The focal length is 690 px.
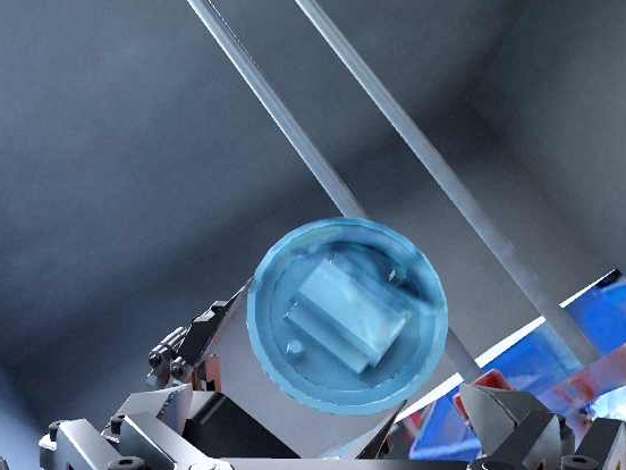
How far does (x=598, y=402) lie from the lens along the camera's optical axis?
0.756m

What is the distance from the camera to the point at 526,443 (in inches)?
5.27

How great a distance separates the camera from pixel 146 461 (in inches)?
5.40

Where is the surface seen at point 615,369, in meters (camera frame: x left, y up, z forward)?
(-0.346, -0.154, 0.794)

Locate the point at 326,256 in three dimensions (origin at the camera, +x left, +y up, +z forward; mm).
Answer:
(-6, -10, 320)

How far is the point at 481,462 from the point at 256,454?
23.8 centimetres

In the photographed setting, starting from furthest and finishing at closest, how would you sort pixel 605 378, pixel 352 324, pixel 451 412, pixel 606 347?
pixel 606 347 → pixel 451 412 → pixel 605 378 → pixel 352 324

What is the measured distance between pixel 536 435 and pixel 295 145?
0.887 meters

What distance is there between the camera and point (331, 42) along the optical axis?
1.067m

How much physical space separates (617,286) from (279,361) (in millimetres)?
1151

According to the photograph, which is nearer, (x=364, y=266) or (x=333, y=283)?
(x=333, y=283)

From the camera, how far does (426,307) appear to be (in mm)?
313

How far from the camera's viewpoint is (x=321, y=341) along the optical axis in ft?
0.982

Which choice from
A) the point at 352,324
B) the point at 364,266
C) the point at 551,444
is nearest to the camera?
the point at 551,444

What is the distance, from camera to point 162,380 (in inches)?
13.48

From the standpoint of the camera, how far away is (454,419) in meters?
1.144

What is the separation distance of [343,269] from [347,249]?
0.045 feet

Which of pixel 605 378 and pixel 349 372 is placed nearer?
pixel 349 372

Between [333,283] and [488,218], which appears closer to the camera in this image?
[333,283]

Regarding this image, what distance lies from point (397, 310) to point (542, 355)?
975 millimetres

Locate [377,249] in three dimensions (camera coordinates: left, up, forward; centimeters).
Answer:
(-3.0, -0.7, 32.2)

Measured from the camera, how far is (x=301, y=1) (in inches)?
42.82

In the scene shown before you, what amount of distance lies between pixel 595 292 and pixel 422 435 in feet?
1.362
